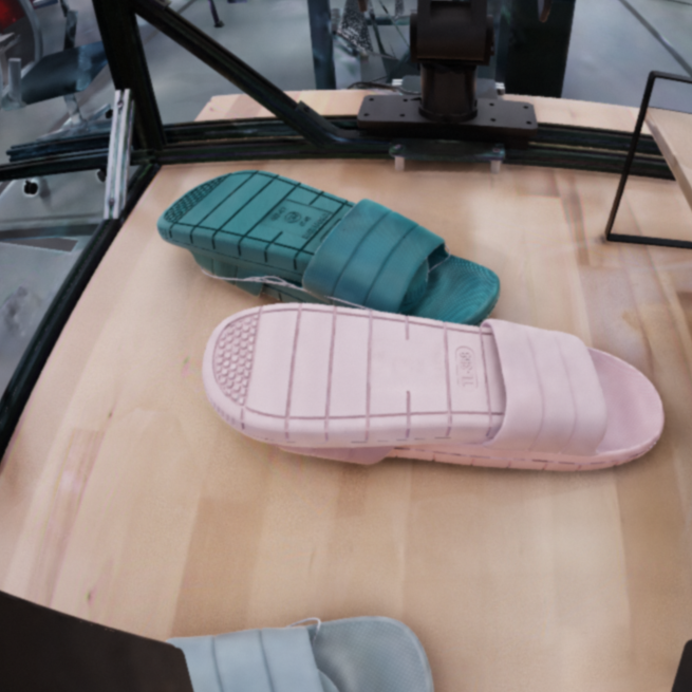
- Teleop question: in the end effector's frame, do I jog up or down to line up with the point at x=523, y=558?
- down
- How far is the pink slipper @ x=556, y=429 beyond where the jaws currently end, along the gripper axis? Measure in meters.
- 0.26 meters
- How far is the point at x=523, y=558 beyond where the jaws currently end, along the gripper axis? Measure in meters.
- 0.25 meters
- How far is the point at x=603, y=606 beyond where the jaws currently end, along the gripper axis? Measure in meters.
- 0.22 meters
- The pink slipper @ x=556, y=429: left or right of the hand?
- right
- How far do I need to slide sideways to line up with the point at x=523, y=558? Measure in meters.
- 0.07 meters to the right
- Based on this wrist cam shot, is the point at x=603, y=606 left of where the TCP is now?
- nope
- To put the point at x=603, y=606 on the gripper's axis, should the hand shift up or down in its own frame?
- down
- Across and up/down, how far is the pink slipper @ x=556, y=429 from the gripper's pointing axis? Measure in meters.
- 0.08 meters to the right, 0.04 meters down
